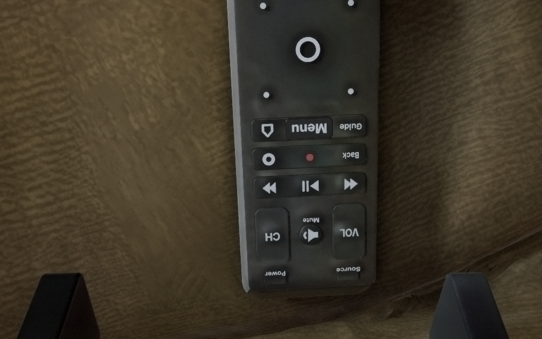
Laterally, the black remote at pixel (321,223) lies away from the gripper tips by 0.7 inches to the right.
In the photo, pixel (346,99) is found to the right of the gripper.
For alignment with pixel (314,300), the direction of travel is right.
